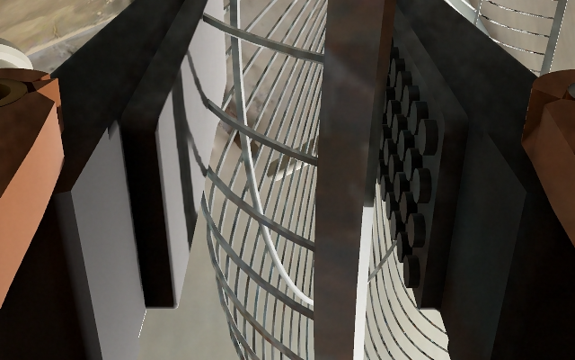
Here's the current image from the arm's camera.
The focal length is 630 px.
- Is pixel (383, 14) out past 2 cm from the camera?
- Yep.
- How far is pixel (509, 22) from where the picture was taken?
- The camera is 112.4 cm from pixel (509, 22).
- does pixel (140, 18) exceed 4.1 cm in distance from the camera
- Yep.
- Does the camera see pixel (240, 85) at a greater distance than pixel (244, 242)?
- Nope.
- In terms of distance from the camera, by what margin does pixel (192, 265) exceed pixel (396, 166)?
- Roughly 59.8 cm farther from the camera.
